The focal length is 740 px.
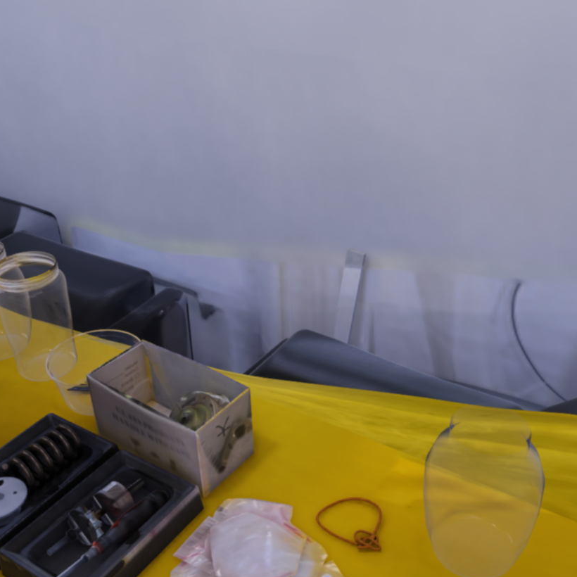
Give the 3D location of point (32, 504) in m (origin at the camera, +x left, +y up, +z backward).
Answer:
(0.295, -0.249, -0.852)

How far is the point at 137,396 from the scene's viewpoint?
1.022 m

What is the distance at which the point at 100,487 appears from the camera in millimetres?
871

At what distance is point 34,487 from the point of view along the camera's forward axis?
2.862 feet

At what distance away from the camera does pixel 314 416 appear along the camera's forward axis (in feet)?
3.398

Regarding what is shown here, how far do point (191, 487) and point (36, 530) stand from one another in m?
0.174

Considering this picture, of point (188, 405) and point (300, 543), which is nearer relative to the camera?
point (300, 543)

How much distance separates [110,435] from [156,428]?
0.368 feet

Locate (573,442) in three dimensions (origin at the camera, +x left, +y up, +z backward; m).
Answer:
(-0.389, -0.210, -1.002)

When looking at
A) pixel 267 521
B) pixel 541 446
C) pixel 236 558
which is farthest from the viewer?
pixel 541 446

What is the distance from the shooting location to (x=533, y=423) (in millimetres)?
1054

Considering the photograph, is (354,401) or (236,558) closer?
(236,558)

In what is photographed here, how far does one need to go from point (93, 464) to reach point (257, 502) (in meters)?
0.204

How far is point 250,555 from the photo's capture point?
0.790 metres

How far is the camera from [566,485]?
0.913 meters

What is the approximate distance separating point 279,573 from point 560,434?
18.50 inches

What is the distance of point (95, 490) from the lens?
0.868 metres
